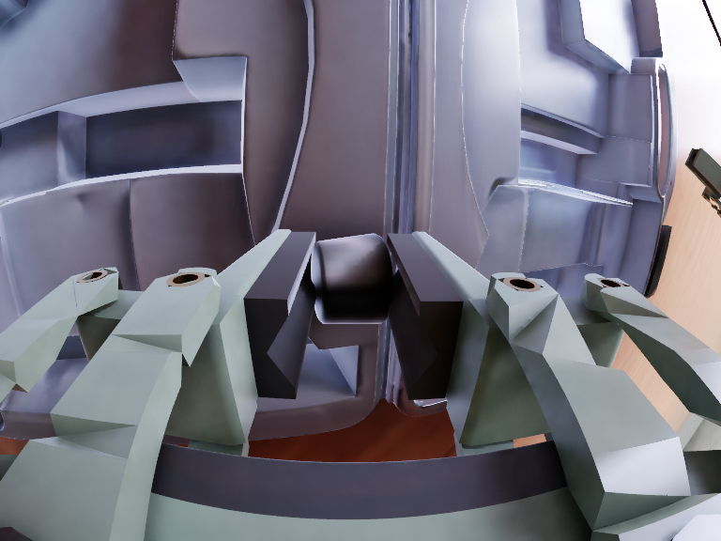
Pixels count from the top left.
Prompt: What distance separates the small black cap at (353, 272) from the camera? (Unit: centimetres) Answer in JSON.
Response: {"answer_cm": 9.0}

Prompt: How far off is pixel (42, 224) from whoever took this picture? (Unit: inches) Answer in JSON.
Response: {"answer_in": 4.0}

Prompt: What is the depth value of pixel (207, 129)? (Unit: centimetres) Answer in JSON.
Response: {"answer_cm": 15.6}

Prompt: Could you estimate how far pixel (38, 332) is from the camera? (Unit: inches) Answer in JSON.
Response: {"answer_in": 1.0}

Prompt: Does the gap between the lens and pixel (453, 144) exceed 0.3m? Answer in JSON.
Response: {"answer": false}

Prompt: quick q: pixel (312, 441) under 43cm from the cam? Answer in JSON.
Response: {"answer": true}

